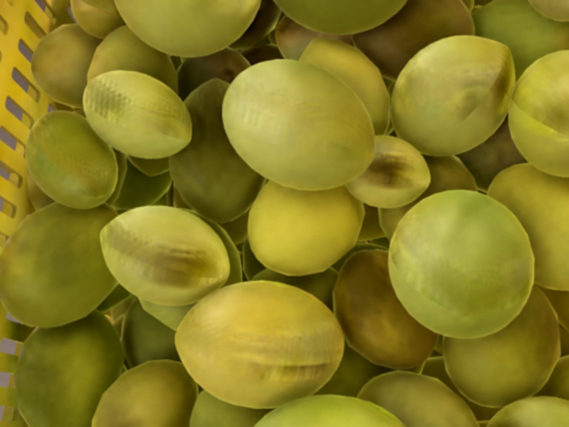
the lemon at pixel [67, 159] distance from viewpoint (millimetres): 288
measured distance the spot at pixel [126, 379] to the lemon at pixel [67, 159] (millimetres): 101
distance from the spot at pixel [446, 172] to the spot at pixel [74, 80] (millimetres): 183
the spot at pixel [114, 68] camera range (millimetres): 316
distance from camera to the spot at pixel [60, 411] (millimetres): 319
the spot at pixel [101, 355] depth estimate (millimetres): 333
